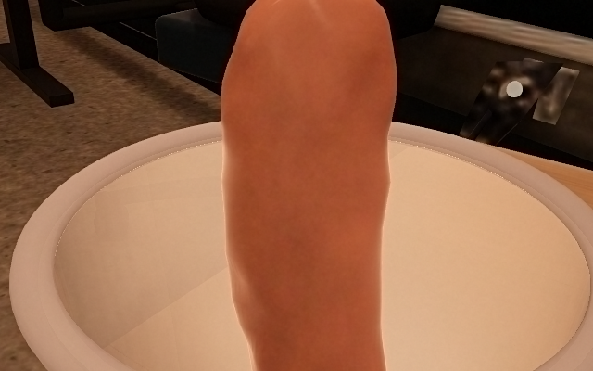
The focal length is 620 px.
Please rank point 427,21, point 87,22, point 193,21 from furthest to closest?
point 87,22 > point 193,21 > point 427,21

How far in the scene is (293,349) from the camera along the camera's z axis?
112mm

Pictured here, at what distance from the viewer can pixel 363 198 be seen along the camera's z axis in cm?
11.3

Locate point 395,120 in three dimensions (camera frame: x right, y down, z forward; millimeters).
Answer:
(209, -138, 1312)

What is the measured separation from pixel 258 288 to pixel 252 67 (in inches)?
1.54

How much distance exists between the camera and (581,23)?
932mm

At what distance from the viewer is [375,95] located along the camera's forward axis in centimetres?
11.3

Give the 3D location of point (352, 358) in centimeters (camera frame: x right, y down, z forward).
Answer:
(1.0, 3.2, 11.5)

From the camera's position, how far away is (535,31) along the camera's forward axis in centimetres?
88.0

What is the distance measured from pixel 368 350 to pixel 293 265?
0.025m

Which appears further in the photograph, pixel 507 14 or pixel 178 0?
pixel 178 0

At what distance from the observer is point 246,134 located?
0.353ft

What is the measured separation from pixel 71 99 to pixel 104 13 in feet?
2.741

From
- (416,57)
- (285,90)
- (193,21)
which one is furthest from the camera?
(416,57)

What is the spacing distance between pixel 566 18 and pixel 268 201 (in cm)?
97.6

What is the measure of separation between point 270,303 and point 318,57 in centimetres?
4.4

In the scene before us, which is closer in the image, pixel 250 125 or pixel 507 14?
pixel 250 125

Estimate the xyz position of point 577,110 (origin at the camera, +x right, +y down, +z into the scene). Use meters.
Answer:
(0.355, -0.094, 0.783)

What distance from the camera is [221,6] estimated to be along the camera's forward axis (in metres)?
0.822

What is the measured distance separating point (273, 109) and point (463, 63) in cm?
85.6

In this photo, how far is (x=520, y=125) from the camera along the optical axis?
856 mm

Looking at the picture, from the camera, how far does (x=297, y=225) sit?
0.347ft

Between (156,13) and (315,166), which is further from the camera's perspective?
(156,13)
